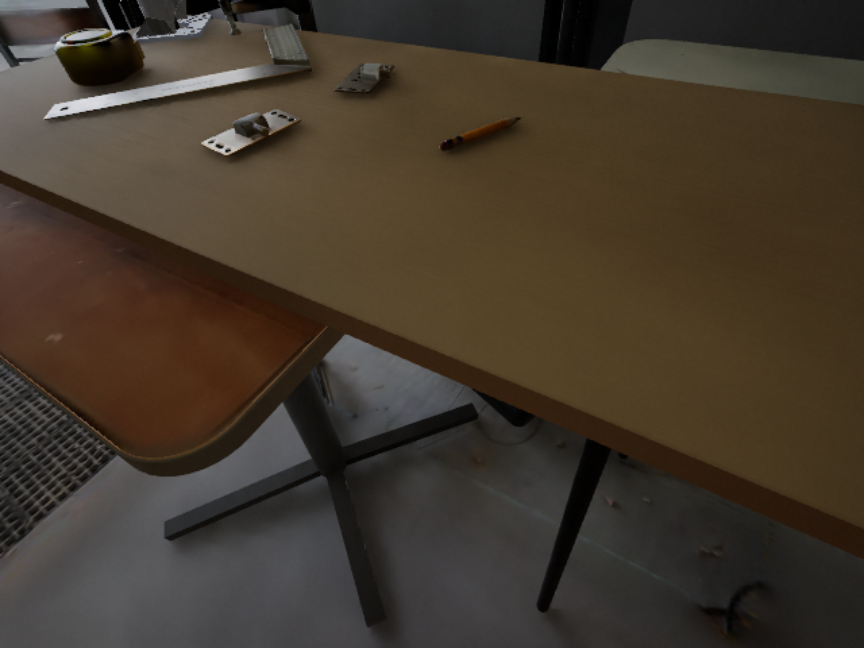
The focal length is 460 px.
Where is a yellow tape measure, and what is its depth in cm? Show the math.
Position in the image: (108, 58)
Edge pixels: (99, 28), (99, 86)
Size in pixels = 86 - 28 = 58 px
True size ≈ 6.5 cm
Depth = focal length * true size / size in pixels = 460 * 6.5 / 58 = 51.6 cm
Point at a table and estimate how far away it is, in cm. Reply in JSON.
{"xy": [169, 351], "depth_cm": 25.2}
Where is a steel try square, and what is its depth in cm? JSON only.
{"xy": [282, 38], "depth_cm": 53.8}
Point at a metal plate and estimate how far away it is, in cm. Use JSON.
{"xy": [246, 137], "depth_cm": 37.7}
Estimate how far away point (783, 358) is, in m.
0.206
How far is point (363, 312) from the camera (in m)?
0.239
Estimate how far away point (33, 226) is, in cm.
34.5
